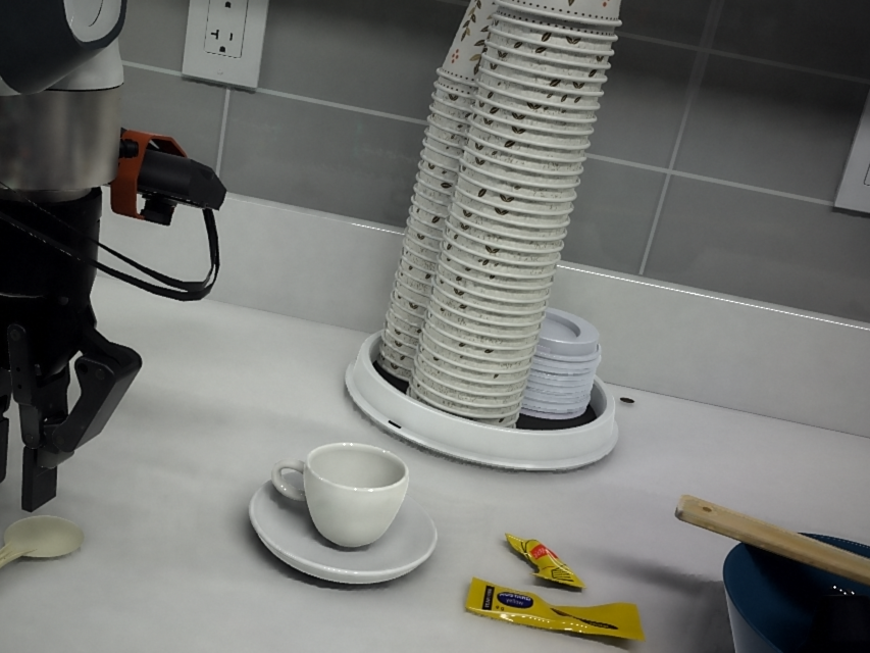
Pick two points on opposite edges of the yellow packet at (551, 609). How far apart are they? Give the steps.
Physical size ≈ 10.1 cm
Opposite edges: (468, 595), (640, 624)
Size in the image = √((640 − 468)² + (624 − 595)²) = 174 px
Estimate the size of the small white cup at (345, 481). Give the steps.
Physical size ≈ 6.6 cm
Opposite edges: (314, 449), (389, 525)
Size in the image = √((389 − 314)² + (525 − 449)²) = 107 px
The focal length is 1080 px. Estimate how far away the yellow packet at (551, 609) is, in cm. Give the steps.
Depth = focal length × physical size ÷ size in the image = 1080 × 10.1 ÷ 174 = 62.7 cm
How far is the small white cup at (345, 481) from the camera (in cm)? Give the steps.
Depth = focal length × physical size ÷ size in the image = 1080 × 6.6 ÷ 107 = 66.6 cm
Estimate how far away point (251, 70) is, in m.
0.971
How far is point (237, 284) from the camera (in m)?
1.027
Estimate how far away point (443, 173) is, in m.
0.850
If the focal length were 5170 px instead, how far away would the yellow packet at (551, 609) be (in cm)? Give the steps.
Depth = focal length × physical size ÷ size in the image = 5170 × 10.1 ÷ 174 = 300.1 cm
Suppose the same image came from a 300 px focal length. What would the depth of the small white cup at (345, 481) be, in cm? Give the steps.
Depth = focal length × physical size ÷ size in the image = 300 × 6.6 ÷ 107 = 18.5 cm
